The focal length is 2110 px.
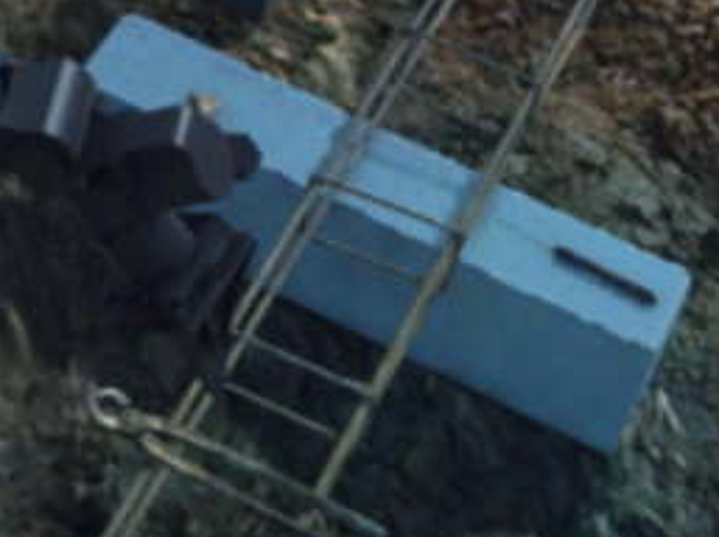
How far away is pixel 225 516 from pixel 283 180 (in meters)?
0.31

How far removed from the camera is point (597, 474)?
2.05 m

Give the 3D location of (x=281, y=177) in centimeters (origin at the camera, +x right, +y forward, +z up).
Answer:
(-7.3, 195.4, 8.5)

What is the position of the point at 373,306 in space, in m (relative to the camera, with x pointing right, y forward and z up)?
(0.013, 2.047, -0.037)

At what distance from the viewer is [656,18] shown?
2.39 meters

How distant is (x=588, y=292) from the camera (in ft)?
6.28

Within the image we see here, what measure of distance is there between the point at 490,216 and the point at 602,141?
1.264 ft

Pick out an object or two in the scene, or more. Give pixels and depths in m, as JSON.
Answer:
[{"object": "light blue rectangular block", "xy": [572, 334], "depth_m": 1.924}, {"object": "steel rebar cage", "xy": [521, 124], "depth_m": 2.005}]

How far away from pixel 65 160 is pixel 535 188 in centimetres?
90.0

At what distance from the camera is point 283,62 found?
2287 mm

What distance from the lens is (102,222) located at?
4.818 ft

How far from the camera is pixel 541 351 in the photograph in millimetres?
1969

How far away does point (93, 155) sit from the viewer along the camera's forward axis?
1439 mm

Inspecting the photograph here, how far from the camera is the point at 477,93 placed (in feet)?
7.53
